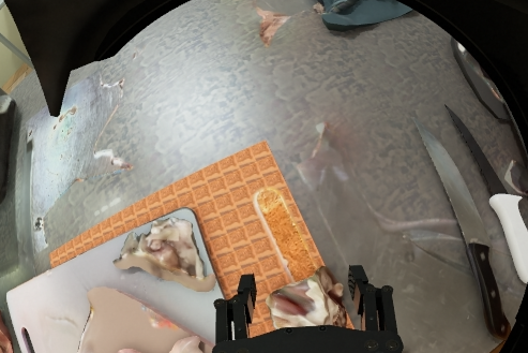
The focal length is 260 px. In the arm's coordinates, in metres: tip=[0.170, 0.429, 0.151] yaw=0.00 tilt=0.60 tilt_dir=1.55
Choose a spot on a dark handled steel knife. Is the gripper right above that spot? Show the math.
Dark handled steel knife: at (450, 174)
Where the gripper would land: (298, 268)
Offset right in the image ≈ 0.204 m
Offset up in the image ≈ 0.094 m
Image right, in the arm's axes = (cos(yaw), sin(yaw)) = (cos(0.00), sin(0.00)) = (1.000, 0.000)
Image up, in the arm's axes = (-sin(yaw), cos(yaw)) = (0.000, 1.000)
Move = offset right * image right + offset up * image up = 0.204 * (1.000, 0.000) + 0.094 * (0.000, 1.000) = (0.204, 0.094) m
Goal = tip + move = (0.170, 0.429) + (0.204, 0.094) = (0.374, 0.523) m
Length of the move = sqrt(0.204^2 + 0.094^2) = 0.225 m
Lined up (within 0.02 m)? 0.225 >= 0.02, so no
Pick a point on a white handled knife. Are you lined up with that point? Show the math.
White handled knife: at (499, 197)
Where the gripper would land: (298, 268)
Offset right in the image ≈ 0.275 m
Offset up in the image ≈ 0.055 m
Image right, in the arm's axes = (cos(yaw), sin(yaw)) = (cos(0.00), sin(0.00)) = (1.000, 0.000)
Image up, in the arm's axes = (-sin(yaw), cos(yaw)) = (0.000, 1.000)
Move = offset right * image right + offset up * image up = 0.275 * (1.000, 0.000) + 0.055 * (0.000, 1.000) = (0.275, 0.055) m
Goal = tip + move = (0.170, 0.429) + (0.275, 0.055) = (0.445, 0.484) m
Length of the move = sqrt(0.275^2 + 0.055^2) = 0.280 m
Lined up (within 0.02 m)? 0.280 >= 0.02, so no
